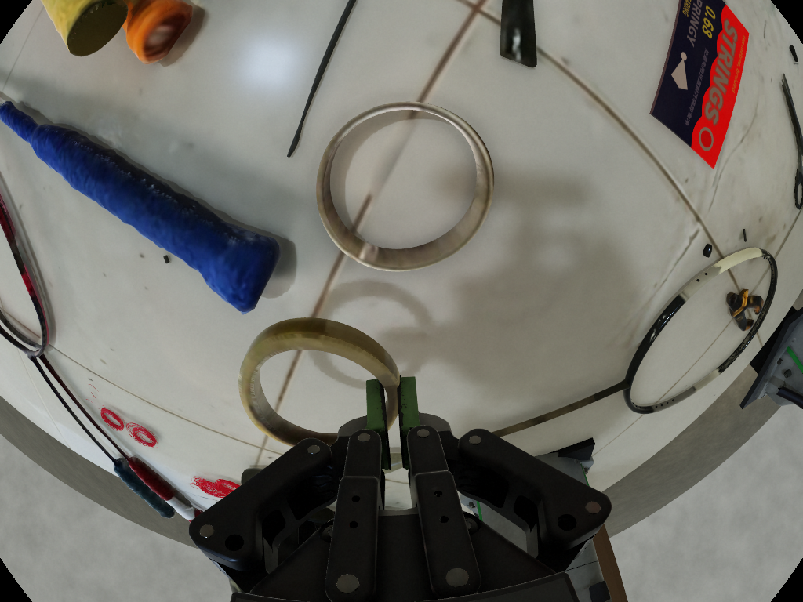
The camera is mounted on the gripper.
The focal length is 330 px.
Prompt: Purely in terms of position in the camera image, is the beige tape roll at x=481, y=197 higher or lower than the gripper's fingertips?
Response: In the camera image, the beige tape roll at x=481, y=197 appears higher than the gripper's fingertips.

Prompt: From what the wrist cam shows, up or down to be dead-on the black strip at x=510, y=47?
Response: Go up to aim at the black strip at x=510, y=47.

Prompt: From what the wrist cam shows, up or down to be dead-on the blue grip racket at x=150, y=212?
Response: Go up to aim at the blue grip racket at x=150, y=212.

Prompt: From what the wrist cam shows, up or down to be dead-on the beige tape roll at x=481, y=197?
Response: Go up to aim at the beige tape roll at x=481, y=197.

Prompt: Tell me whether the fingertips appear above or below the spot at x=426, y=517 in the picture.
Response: In the picture, the fingertips are above the spot at x=426, y=517.

